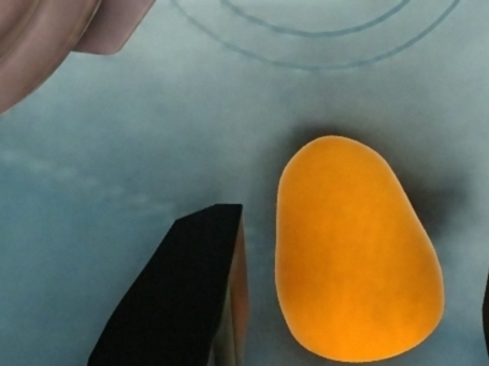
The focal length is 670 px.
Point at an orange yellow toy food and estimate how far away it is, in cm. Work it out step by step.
Pixel: (380, 266)
Opposite edges: (359, 143), (359, 361)
Apparent size = 361 − 143 = 218 px
Physical size ≈ 3.9 cm
Distance = focal length × physical size ÷ apparent size = 670 × 3.9 ÷ 218 = 12.0 cm
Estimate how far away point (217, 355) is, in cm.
8.8
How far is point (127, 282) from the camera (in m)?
0.132
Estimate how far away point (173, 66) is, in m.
0.121
